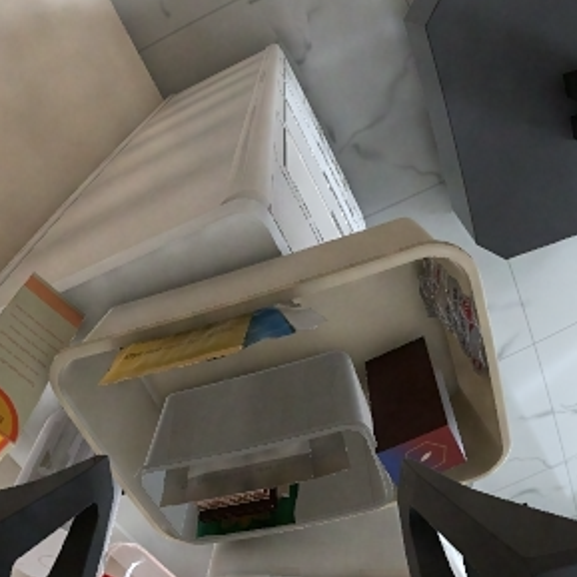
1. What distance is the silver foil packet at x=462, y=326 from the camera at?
31.1 centimetres
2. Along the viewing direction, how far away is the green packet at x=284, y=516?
36.1 centimetres
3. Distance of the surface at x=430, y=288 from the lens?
34.6 centimetres
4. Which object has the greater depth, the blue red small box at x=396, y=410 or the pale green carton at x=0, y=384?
the blue red small box
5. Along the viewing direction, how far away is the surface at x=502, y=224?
119.3 centimetres
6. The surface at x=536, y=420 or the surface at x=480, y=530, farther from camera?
the surface at x=536, y=420
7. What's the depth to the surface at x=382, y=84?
127.5 centimetres
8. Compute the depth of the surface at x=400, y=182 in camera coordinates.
139.6 centimetres
